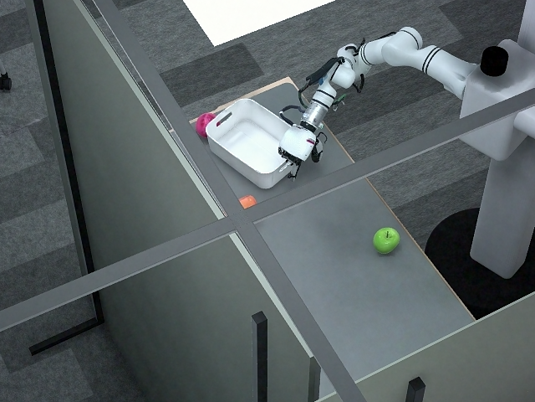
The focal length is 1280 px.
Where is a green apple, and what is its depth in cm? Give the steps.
Position in the image: (389, 242)
Opposite edges: (376, 249), (395, 230)
Size in the image = √((395 - 376)² + (249 - 230)²) = 27 px
Real size ≈ 8.1 cm
Distance from the camera = focal length × real size / size in the image = 1280 × 8.1 / 27 = 384.0 cm
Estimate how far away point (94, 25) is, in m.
2.982
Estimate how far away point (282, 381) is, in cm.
268.9
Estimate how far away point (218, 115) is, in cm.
405.6
